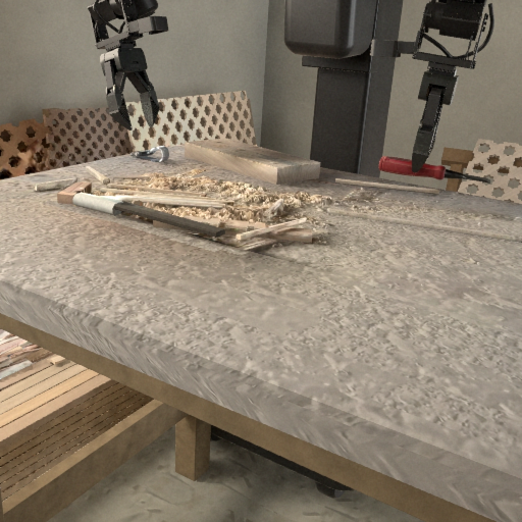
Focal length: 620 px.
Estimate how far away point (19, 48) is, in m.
2.162
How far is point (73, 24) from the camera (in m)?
2.332
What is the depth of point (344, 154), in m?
1.619
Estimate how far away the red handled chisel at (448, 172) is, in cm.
107.7
